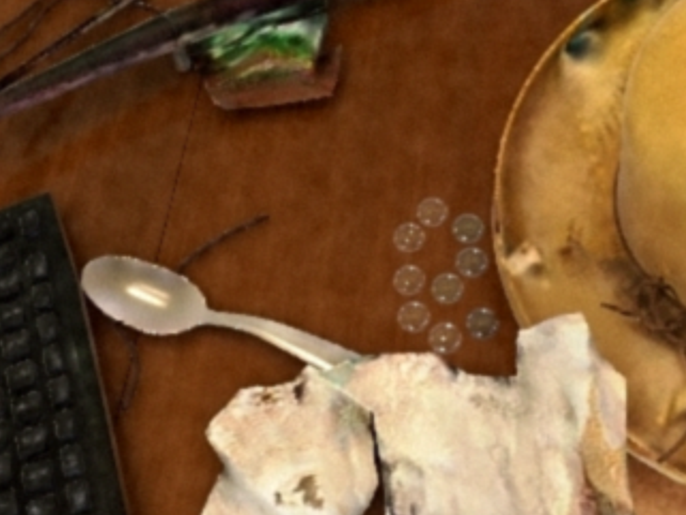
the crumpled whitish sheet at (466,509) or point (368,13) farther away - Point (368,13)
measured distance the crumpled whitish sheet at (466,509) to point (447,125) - 0.247 m
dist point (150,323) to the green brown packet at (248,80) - 0.163 m
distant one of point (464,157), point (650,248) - Point (464,157)
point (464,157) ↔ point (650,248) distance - 0.145 m
